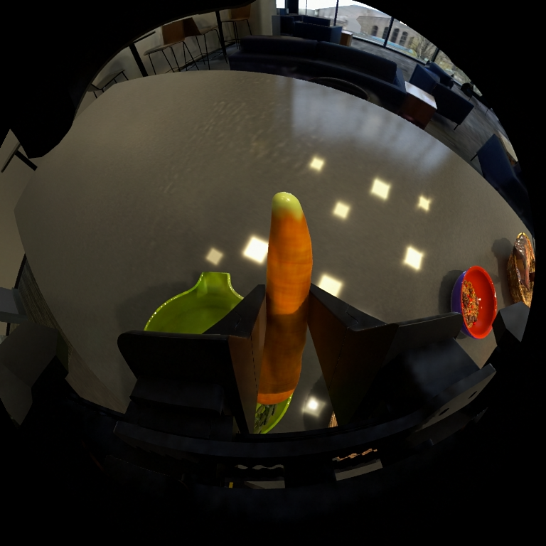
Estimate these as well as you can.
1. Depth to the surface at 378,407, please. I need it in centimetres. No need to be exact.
4
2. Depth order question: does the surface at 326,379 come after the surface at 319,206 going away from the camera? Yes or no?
No.
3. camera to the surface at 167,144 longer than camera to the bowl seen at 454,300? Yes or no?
Yes.
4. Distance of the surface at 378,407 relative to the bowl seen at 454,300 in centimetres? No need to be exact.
36
